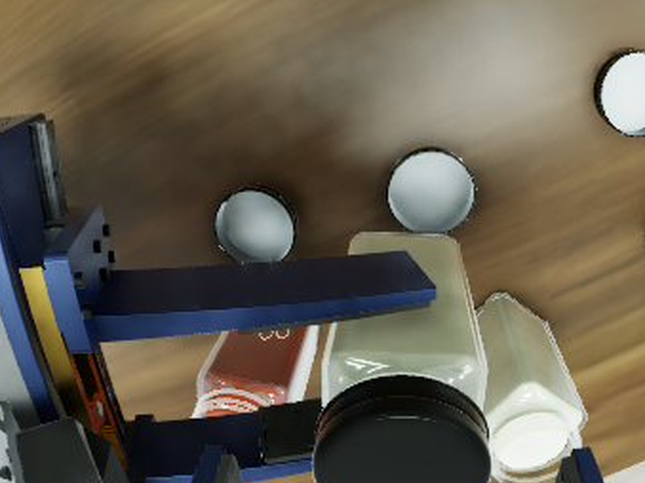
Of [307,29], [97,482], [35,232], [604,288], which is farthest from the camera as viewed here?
[604,288]

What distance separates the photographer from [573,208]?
24.9 cm

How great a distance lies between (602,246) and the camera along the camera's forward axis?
0.833 ft

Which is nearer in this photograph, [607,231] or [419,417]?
[419,417]

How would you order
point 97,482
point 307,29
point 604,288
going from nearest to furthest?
1. point 97,482
2. point 307,29
3. point 604,288

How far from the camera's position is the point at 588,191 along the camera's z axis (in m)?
0.244

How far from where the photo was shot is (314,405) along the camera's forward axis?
17.2 centimetres

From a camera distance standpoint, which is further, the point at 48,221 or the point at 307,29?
the point at 307,29

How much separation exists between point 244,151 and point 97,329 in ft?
0.500

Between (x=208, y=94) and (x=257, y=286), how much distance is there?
0.145m

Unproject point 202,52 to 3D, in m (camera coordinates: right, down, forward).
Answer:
(-0.060, -0.089, 0.248)

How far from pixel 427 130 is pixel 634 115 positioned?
0.335 feet

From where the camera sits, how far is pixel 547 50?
22.2 centimetres

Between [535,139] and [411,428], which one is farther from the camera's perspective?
[535,139]

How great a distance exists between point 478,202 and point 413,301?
0.433 ft

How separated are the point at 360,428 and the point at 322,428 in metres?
0.013

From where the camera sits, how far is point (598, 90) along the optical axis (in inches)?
8.52

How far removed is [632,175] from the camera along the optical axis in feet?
0.780

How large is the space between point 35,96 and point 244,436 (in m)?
0.221

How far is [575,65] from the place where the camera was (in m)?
0.223

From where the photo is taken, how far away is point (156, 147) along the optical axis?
0.269 metres

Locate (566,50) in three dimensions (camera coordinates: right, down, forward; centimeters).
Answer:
(11.1, -8.7, 22.1)

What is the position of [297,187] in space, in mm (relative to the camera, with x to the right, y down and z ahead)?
(-12, -26, 266)
